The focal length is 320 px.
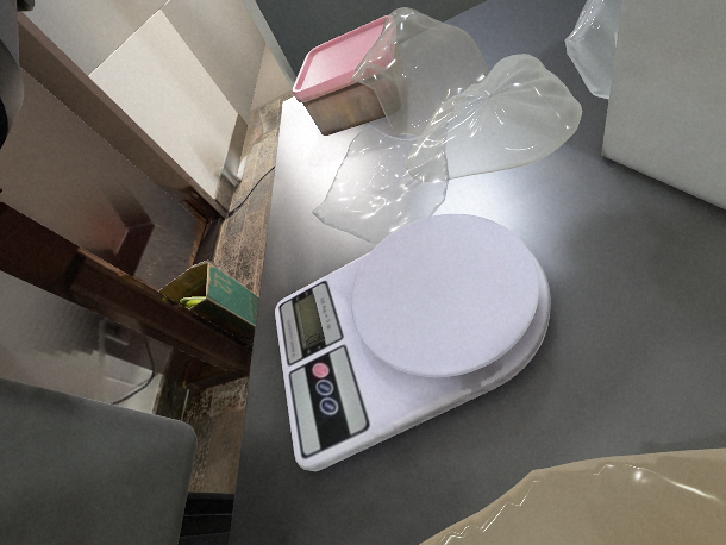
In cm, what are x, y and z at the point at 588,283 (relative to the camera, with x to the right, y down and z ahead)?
(16.8, 0.8, 23.4)

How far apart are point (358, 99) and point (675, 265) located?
1.343 ft

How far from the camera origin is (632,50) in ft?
0.706

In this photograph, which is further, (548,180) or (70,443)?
(548,180)

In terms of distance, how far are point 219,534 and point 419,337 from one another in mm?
394

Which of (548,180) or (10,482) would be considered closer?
(10,482)

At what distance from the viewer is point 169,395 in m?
1.405

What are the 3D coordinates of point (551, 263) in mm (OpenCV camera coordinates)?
(152, -7, 254)

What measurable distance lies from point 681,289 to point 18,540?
0.409 m

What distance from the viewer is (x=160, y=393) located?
1.371m

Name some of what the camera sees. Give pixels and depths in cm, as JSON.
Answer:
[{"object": "clear plastic bag", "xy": [496, 138], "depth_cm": 30.1}, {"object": "white digital kitchen scale", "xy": [486, 307], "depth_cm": 21.4}]

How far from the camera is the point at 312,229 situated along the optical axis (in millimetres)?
400

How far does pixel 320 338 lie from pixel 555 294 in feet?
0.622

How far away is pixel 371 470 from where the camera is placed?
22.2 cm

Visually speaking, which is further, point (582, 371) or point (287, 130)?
point (287, 130)

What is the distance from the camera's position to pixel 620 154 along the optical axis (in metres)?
0.271

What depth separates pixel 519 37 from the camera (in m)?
0.460

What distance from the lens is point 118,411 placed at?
232mm
